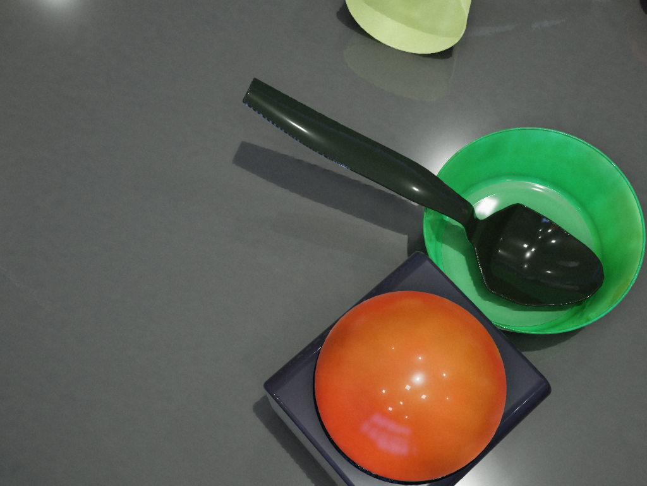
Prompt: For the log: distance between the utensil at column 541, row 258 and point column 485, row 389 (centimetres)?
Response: About 15 cm.

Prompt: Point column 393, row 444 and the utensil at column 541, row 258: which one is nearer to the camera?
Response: Point column 393, row 444.

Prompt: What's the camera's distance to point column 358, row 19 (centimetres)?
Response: About 56 cm.

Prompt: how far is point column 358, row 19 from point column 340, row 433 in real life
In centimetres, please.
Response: About 28 cm.

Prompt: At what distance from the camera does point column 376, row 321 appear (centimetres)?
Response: About 40 cm.

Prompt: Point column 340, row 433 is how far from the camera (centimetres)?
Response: About 40 cm.

